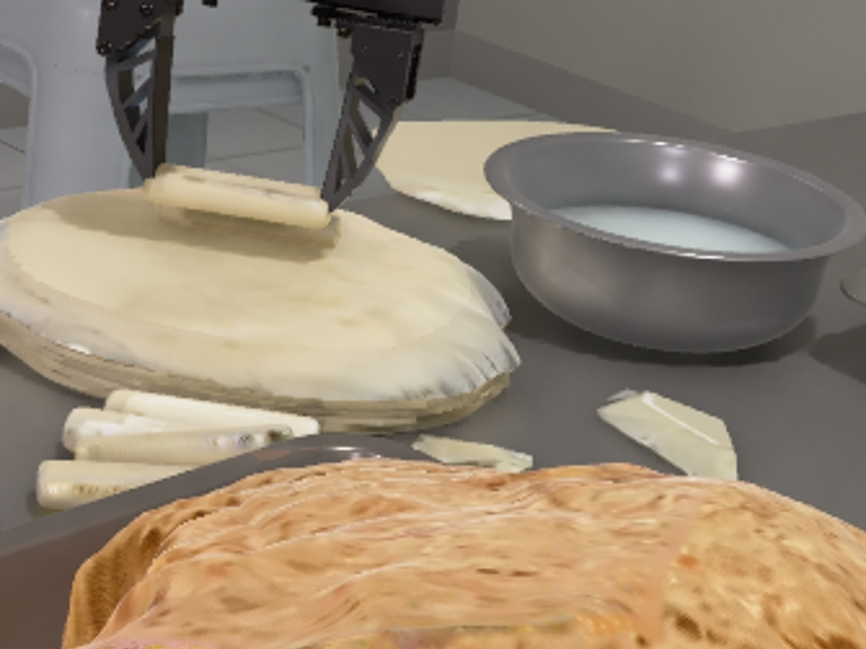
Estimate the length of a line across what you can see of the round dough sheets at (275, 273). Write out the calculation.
Physical size ≈ 19.9 cm
Edges: (8, 246), (470, 293)
Size in the image = √((470 − 8)² + (293 − 246)²) = 464 px
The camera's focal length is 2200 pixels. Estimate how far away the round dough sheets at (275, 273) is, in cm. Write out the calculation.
Depth = focal length × physical size ÷ size in the image = 2200 × 19.9 ÷ 464 = 94.4 cm
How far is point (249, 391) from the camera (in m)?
0.875
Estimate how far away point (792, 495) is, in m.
0.914
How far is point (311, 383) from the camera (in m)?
0.879
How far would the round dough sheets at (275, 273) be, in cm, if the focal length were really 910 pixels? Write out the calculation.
Depth = focal length × physical size ÷ size in the image = 910 × 19.9 ÷ 464 = 39.0 cm
